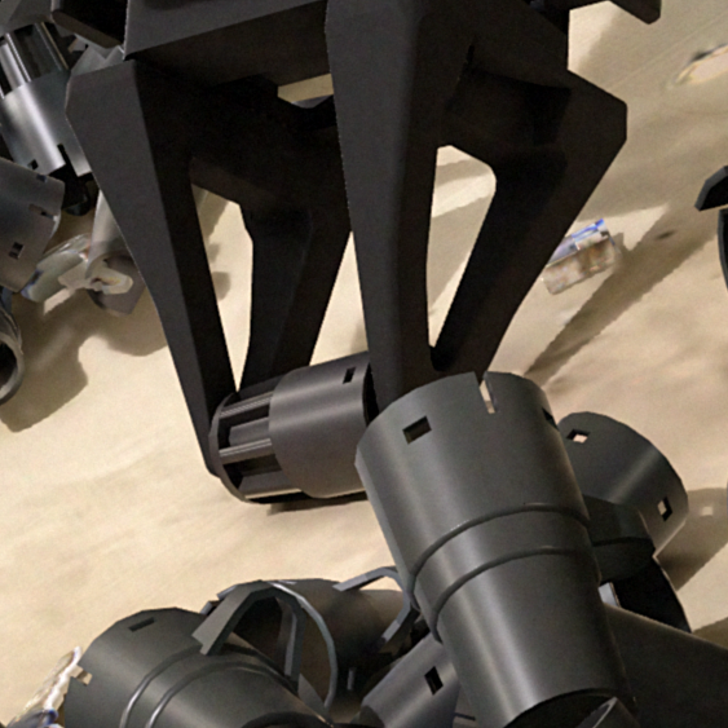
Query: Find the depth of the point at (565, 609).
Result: 38.2 cm
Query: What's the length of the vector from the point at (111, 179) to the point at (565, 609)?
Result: 24.8 cm
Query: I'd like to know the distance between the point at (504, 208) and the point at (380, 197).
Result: 4.0 cm
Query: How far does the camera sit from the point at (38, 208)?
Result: 68.4 cm
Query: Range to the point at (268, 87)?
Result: 67.3 cm
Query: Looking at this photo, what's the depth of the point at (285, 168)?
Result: 63.6 cm
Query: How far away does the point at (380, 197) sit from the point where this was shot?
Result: 57.4 cm
